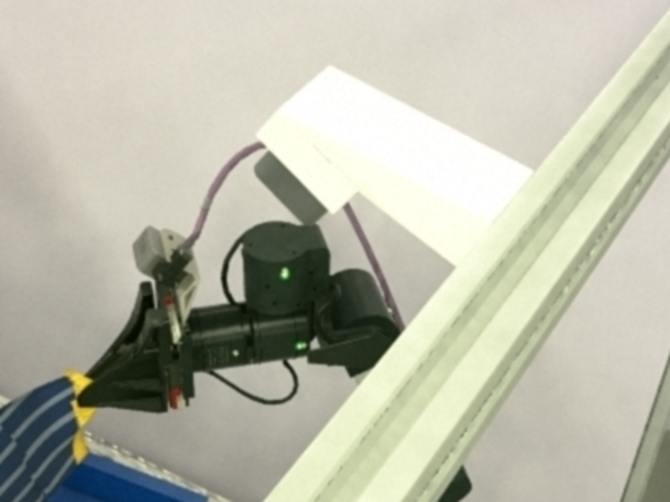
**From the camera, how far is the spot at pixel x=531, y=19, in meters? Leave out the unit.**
1.26

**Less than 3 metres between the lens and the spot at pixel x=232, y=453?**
yes

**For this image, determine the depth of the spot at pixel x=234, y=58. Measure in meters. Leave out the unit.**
1.45

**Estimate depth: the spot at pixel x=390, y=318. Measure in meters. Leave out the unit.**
1.20

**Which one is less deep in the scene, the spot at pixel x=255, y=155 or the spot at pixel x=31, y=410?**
spot at pixel x=31, y=410

